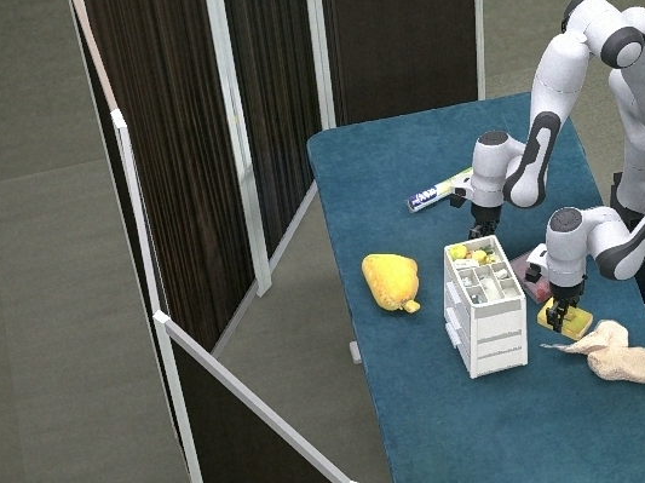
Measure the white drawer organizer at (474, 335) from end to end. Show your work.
Real size: about 31.7 cm
Edge pixels: (468, 241), (499, 370)
Apparent size = sqrt((499 - 468)^2 + (370 - 241)^2) = 133 px
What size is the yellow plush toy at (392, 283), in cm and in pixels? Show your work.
Real size: about 12.6 cm
Edge pixels: (368, 283), (418, 283)
Apparent size = 418 - 368 = 50 px
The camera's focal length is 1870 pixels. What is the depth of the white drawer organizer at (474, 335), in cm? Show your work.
Depth = focal length * real size / apparent size = 1870 * 31.7 / 133 = 445.7 cm
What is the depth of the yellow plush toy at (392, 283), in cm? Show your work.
Depth = focal length * real size / apparent size = 1870 * 12.6 / 50 = 471.2 cm
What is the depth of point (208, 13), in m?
4.821
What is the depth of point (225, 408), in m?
3.310
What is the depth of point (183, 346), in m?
3.294
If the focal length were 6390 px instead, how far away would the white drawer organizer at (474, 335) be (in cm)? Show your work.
Depth = focal length * real size / apparent size = 6390 * 31.7 / 133 = 1523.0 cm
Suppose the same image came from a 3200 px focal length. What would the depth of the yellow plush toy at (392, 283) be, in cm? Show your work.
Depth = focal length * real size / apparent size = 3200 * 12.6 / 50 = 806.4 cm
